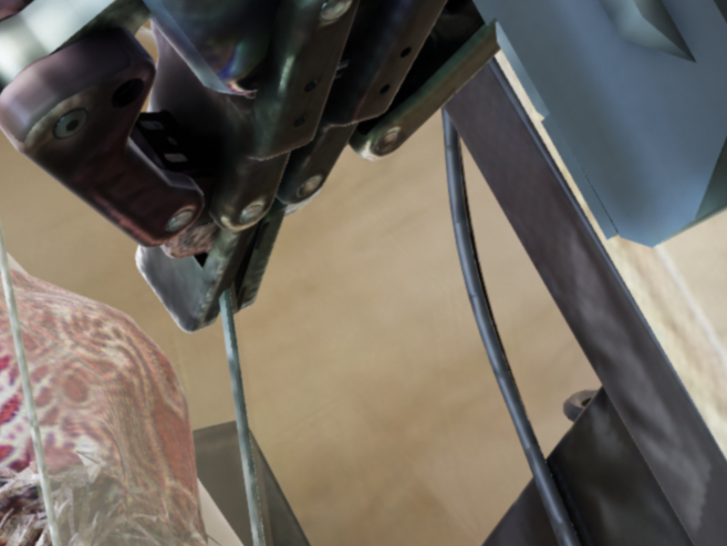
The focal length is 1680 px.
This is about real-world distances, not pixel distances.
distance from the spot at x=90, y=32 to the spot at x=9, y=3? about 13 millimetres
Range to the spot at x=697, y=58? about 157 millimetres
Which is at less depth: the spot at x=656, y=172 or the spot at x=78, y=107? the spot at x=656, y=172
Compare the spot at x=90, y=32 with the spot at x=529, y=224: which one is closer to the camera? the spot at x=90, y=32
